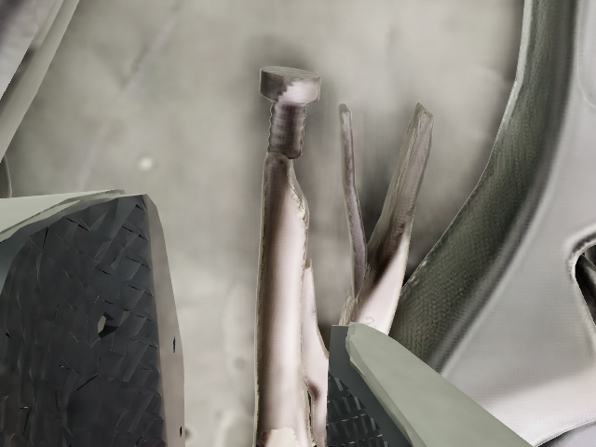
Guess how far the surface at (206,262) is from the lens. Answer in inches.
~5.5 inches.
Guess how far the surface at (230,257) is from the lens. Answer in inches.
~5.5 inches.
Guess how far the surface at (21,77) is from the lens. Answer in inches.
~3.0 inches.
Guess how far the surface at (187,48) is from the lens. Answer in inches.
~4.6 inches.
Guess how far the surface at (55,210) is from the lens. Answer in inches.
~1.8 inches.
